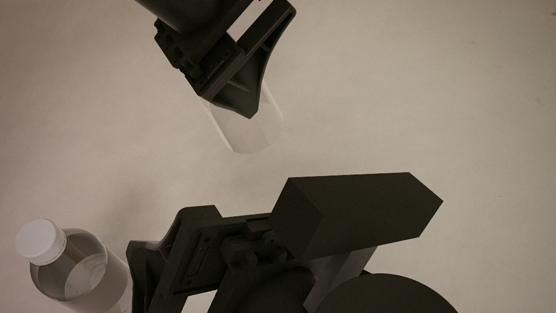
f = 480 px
Determine whether pixel (36, 309) or pixel (335, 225) is closer to the camera. pixel (335, 225)
Depth of pixel (121, 7) from the viewer? Say it as you would aloud. six hundred ninety-four millimetres
What's the z-distance of pixel (159, 173) from the camera? Say it as you would aloud. five hundred fifty-seven millimetres
